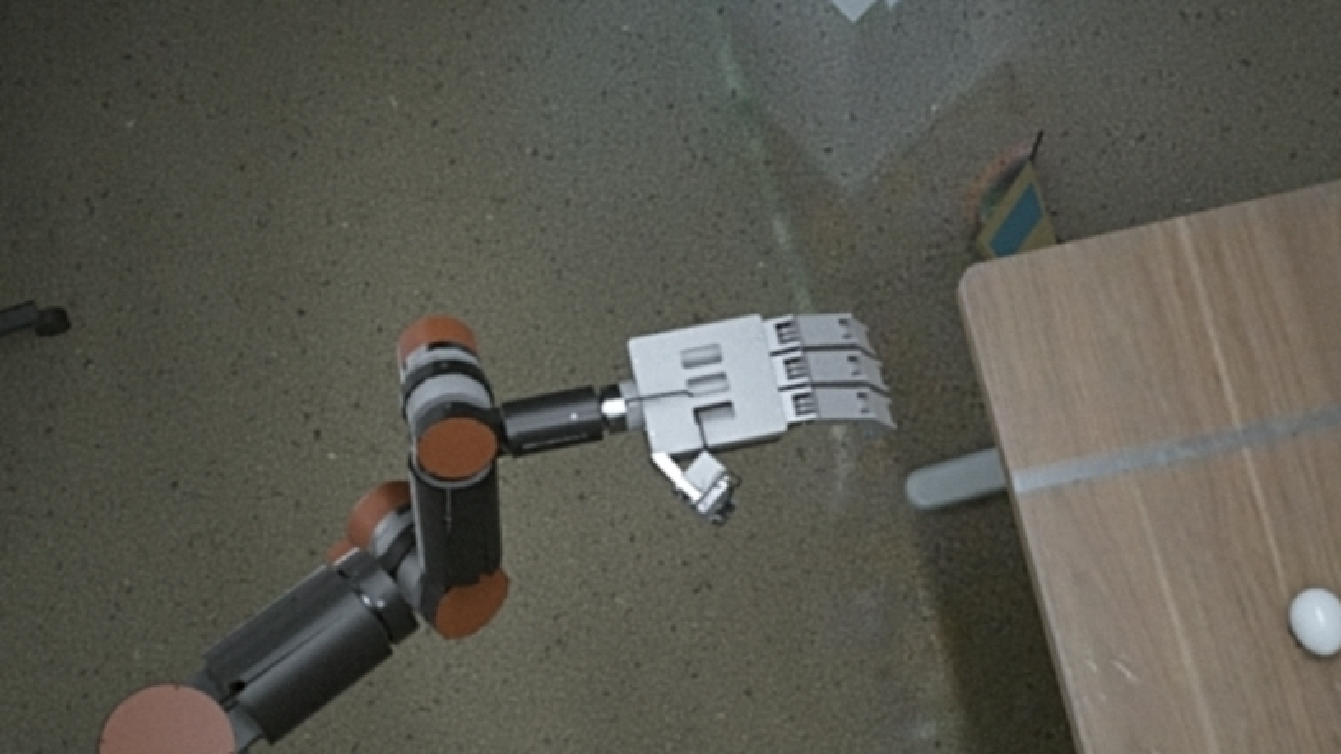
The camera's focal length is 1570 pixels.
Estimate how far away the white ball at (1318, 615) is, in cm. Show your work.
Real size ~ 5.7 cm
Edge pixels: (1318, 589), (1318, 653)
Size in pixels = 653 - 589 = 64 px
Depth = focal length * real size / size in pixels = 1570 * 5.7 / 64 = 139.8 cm
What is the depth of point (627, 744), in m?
2.368
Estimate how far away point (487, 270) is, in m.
2.490
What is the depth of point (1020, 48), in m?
2.512
